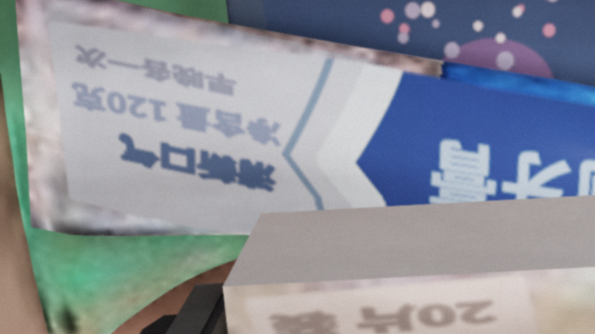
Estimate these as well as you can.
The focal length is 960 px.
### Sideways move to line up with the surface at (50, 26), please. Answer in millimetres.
90 millimetres to the left

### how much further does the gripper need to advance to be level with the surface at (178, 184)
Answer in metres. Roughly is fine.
0.08 metres

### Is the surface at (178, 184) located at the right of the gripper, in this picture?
no

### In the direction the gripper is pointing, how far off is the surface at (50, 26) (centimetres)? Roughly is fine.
9 centimetres

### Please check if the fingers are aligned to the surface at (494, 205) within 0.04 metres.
yes

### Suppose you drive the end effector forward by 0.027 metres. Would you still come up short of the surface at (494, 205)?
no

